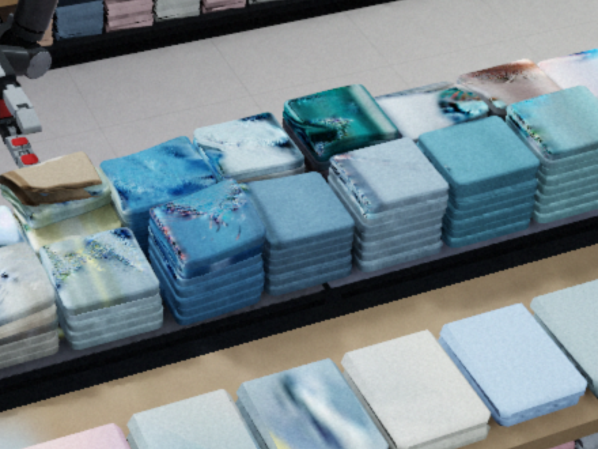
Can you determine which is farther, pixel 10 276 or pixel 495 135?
pixel 495 135

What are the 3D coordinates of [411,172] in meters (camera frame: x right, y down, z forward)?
(0.210, -0.098, 2.837)

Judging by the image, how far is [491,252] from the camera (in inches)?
114.76

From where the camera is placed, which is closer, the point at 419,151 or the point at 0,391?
the point at 0,391

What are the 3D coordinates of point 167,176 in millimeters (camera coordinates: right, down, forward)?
(-245, -90, 2854)

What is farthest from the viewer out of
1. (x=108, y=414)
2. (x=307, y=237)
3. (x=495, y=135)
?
(x=495, y=135)

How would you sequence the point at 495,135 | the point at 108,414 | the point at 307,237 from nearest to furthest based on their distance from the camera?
1. the point at 108,414
2. the point at 307,237
3. the point at 495,135

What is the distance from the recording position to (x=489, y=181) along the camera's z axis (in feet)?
9.346

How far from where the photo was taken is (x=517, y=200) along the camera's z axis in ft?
9.557

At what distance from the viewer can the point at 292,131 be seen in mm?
2981

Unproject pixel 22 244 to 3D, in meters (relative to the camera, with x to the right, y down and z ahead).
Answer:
(-0.486, 0.035, 2.687)

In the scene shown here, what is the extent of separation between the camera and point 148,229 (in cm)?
275.5

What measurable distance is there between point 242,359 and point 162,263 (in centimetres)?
22.9

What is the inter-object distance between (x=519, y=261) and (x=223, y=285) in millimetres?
590

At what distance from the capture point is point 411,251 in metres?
2.869

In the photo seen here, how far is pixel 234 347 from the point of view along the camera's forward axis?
2680 mm

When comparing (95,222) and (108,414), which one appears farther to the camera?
(95,222)

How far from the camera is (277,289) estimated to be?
277.7cm

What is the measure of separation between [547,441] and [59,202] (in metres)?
0.978

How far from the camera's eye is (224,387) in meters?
2.603

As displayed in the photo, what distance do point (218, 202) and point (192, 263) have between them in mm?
153

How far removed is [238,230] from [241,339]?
0.636ft

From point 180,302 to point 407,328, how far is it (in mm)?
411
